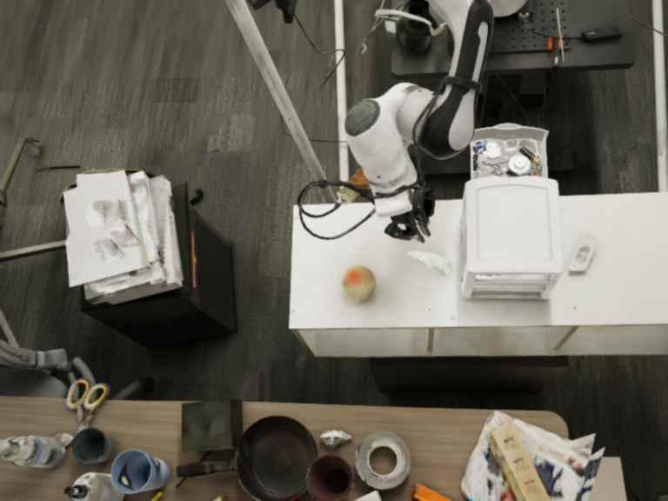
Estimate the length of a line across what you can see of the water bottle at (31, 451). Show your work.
Actual size ~ 6.3 cm
Opposite edges: (31, 466), (33, 435)
Size in pixels = sqrt((33 - 31)**2 + (466 - 435)**2) = 31 px
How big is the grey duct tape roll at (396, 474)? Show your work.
Actual size ~ 11.4 cm
Opposite edges: (382, 431), (382, 489)
Size in pixels = 489 - 431 = 58 px
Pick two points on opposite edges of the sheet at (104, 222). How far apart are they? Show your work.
Actual size ~ 20.8 cm
Opposite edges: (66, 233), (140, 213)
Size in pixels = sqrt((140 - 66)**2 + (233 - 213)**2) = 77 px
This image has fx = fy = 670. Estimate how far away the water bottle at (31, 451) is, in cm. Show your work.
Distance = focal length * actual size / size in pixels = 670 * 6.3 / 31 = 136.2 cm
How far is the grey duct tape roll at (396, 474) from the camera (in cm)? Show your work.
Distance = focal length * actual size / size in pixels = 670 * 11.4 / 58 = 131.7 cm
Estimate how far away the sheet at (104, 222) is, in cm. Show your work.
Distance = focal length * actual size / size in pixels = 670 * 20.8 / 77 = 181.0 cm
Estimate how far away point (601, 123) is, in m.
2.42
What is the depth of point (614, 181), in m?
2.33
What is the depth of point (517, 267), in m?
1.27
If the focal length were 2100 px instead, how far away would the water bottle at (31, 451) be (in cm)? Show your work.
Distance = focal length * actual size / size in pixels = 2100 * 6.3 / 31 = 426.8 cm
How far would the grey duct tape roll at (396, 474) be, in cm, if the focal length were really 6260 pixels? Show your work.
Distance = focal length * actual size / size in pixels = 6260 * 11.4 / 58 = 1230.4 cm
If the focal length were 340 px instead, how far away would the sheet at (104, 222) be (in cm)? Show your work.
Distance = focal length * actual size / size in pixels = 340 * 20.8 / 77 = 91.8 cm
